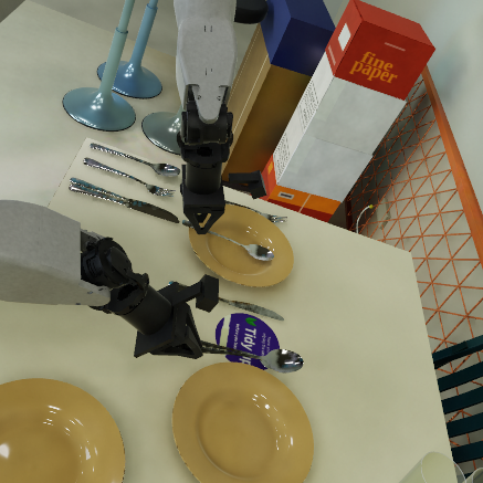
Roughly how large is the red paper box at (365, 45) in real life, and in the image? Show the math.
True size ≈ 34.1 cm
Endpoints: (333, 33), (424, 68)
Apparent size = √((424 - 333)² + (68 - 33)²) = 97 px
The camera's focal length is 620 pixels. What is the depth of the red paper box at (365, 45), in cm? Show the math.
Depth = focal length · true size / apparent size = 620 · 34.1 / 97 = 218.0 cm
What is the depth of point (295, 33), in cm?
226.1
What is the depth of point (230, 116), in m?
0.93
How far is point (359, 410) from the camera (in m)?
1.06
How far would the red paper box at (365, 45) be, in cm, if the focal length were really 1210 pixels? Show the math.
Depth = focal length · true size / apparent size = 1210 · 34.1 / 97 = 425.4 cm
